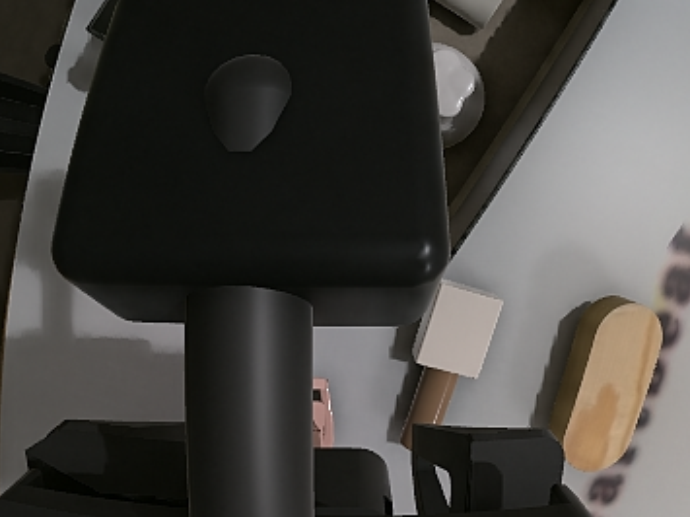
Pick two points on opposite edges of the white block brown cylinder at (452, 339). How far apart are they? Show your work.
Physical size ≈ 3.9 cm
Opposite edges: (442, 371), (470, 287)
Size in pixels = √((470 − 442)² + (371 − 287)²) = 89 px
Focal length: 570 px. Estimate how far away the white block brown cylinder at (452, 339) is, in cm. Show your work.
Depth = focal length × physical size / size in pixels = 570 × 3.9 / 89 = 25.0 cm
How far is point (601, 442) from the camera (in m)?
0.245
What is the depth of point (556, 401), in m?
0.266
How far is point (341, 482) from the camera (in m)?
0.088
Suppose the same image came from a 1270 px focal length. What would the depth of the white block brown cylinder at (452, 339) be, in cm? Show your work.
Depth = focal length × physical size / size in pixels = 1270 × 3.9 / 89 = 55.7 cm
